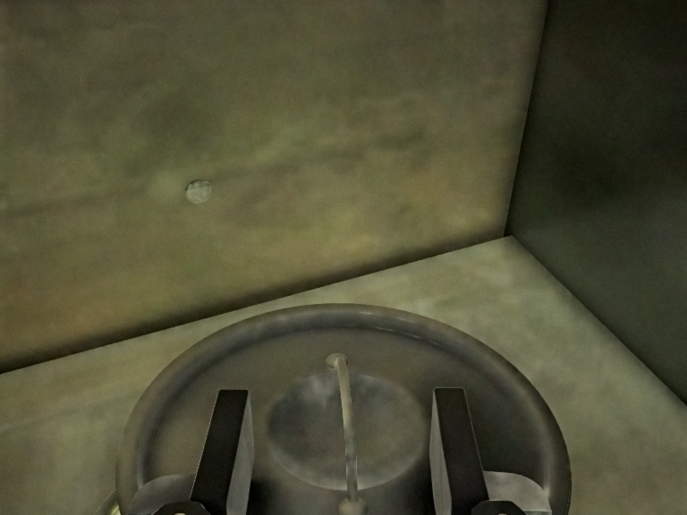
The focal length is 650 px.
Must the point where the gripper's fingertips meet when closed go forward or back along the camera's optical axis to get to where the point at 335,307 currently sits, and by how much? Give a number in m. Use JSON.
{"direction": "forward", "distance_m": 0.065}

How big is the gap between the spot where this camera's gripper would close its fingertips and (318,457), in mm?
23

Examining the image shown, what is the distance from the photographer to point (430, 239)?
34.1cm

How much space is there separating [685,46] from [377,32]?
0.112 metres

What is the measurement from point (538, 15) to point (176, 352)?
0.217 metres

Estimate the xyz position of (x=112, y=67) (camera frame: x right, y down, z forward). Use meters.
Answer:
(-0.081, -0.067, 0.229)

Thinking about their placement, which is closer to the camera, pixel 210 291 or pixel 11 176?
pixel 11 176

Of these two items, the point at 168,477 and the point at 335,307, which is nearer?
the point at 168,477

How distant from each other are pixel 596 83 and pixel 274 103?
0.435ft

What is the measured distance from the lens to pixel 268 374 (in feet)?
0.650

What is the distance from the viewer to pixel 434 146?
306mm

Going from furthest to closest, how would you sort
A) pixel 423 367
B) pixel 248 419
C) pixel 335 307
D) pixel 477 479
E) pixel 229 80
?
pixel 229 80, pixel 335 307, pixel 423 367, pixel 248 419, pixel 477 479

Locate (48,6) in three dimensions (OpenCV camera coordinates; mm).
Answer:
(-95, -81, 211)

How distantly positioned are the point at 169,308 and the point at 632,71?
219 millimetres

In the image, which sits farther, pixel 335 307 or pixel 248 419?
pixel 335 307

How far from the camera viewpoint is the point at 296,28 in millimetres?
247

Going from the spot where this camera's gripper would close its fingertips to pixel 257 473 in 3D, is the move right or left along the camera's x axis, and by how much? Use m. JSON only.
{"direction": "left", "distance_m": 0.021}

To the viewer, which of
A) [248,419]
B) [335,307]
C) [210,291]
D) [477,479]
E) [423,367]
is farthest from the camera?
[210,291]

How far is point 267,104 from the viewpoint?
26.0 centimetres

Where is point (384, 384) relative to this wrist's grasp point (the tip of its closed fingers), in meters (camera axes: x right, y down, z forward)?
(0.013, -0.002, 0.031)

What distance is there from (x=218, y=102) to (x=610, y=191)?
166mm

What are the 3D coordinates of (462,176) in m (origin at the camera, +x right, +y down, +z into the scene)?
(0.059, -0.040, 0.324)

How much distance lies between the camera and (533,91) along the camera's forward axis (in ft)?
1.011

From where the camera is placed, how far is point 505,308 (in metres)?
0.309

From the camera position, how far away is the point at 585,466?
24.2 centimetres

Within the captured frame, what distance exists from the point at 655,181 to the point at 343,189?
0.130m

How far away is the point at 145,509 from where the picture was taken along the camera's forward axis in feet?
0.407
